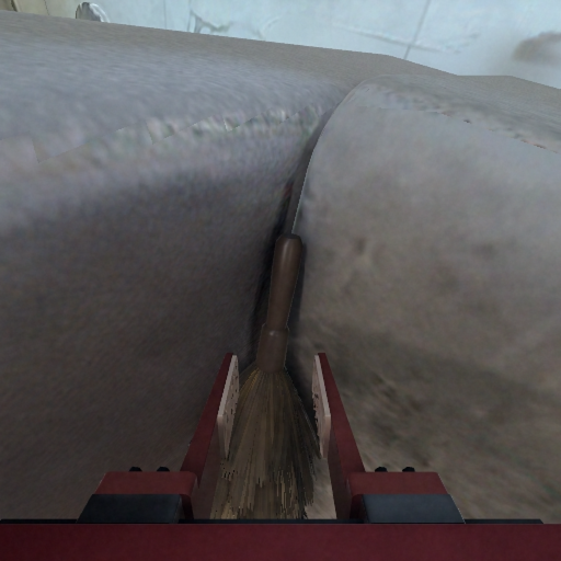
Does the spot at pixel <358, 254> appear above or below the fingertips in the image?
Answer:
The spot at pixel <358, 254> appears above the fingertips in the image.
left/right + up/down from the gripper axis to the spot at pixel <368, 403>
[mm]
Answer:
It's 55 mm right and 34 mm down in the gripper's frame.
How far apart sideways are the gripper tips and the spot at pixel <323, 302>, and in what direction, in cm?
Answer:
It's 2.6 cm right.
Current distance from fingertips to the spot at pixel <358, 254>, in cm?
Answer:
7.2 cm.
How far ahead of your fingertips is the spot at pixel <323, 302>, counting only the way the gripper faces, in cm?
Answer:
Around 2.5 cm to go.
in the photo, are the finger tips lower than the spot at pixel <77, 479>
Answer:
No.
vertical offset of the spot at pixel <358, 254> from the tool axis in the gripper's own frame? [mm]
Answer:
For the arm to point straight at the spot at pixel <358, 254>, its up/down shift in gripper coordinates is 60 mm up.
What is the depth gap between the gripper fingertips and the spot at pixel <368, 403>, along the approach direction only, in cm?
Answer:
Approximately 1.4 cm.
